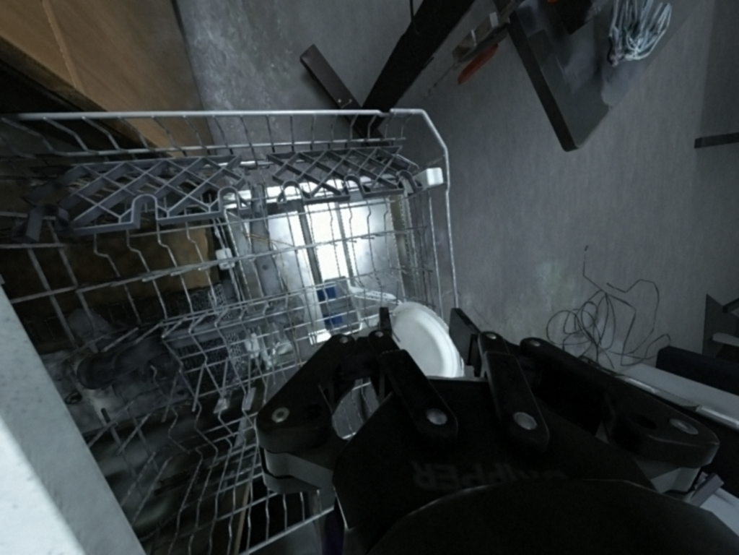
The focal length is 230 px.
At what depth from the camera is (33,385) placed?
12.5cm

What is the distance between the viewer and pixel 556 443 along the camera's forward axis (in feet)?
0.22

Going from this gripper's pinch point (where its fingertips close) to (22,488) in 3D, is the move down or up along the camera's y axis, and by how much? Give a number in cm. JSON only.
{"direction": "down", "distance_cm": 7.5}

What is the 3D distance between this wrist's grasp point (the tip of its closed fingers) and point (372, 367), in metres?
0.06

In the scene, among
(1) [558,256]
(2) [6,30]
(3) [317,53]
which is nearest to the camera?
(2) [6,30]

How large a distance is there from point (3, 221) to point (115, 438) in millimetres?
614

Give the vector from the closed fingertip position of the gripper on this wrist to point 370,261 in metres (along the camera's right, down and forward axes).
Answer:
(-0.031, -0.090, 0.689)

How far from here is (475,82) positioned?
1.10 meters

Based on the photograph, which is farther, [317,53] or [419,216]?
[419,216]

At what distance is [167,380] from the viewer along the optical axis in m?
0.61

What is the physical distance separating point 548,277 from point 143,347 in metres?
1.84

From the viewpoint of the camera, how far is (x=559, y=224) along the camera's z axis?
1.42 meters

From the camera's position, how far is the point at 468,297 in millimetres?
1288

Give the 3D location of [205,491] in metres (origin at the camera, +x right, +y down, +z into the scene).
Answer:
(-0.291, 0.378, 0.411)

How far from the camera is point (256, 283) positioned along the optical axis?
748 mm

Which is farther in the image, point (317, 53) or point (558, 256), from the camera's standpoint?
point (558, 256)

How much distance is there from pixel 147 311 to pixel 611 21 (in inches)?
47.57

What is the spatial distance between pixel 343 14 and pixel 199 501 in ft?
4.78

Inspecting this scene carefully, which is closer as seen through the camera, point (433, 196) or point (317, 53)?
point (317, 53)

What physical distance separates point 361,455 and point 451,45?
150.6 cm

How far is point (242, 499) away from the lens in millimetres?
412

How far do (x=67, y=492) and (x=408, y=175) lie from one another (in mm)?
391

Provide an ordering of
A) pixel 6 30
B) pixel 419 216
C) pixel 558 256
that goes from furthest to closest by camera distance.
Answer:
pixel 558 256 > pixel 419 216 > pixel 6 30

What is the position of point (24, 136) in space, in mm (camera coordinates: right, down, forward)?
(-360, -146, 242)

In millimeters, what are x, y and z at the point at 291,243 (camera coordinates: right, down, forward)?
(-258, -112, 772)

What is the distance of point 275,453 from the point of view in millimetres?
70

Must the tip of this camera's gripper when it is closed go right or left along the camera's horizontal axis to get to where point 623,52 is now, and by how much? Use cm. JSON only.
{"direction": "right", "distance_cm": 34.0}
